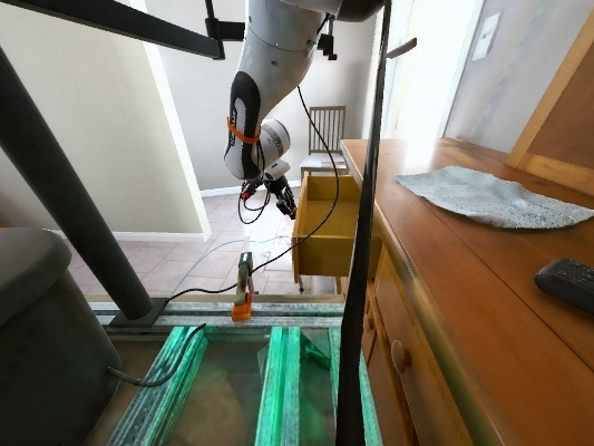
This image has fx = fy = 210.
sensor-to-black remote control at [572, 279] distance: 0.176m
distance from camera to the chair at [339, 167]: 2.043m
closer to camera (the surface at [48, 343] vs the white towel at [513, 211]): the surface at [48, 343]
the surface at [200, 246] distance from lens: 1.746m
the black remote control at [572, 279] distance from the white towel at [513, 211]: 0.183m
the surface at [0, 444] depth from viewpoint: 0.141m
